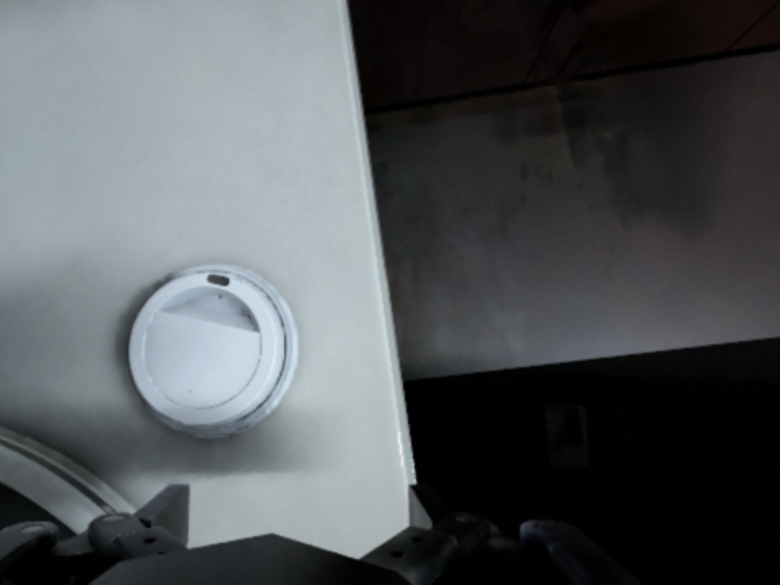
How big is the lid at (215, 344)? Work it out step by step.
True span ≈ 9.0 cm
Endpoints: (174, 428), (252, 271)
Span in the image = √((252 - 174)² + (428 - 271)²) = 175 px
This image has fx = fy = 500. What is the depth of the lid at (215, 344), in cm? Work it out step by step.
Depth = focal length · true span / span in the image = 500 · 9.0 / 175 = 25.7 cm
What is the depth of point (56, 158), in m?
0.29
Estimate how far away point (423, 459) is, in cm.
105.9
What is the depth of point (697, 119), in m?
1.13
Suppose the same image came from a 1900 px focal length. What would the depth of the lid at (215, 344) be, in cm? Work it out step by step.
Depth = focal length · true span / span in the image = 1900 · 9.0 / 175 = 97.7 cm
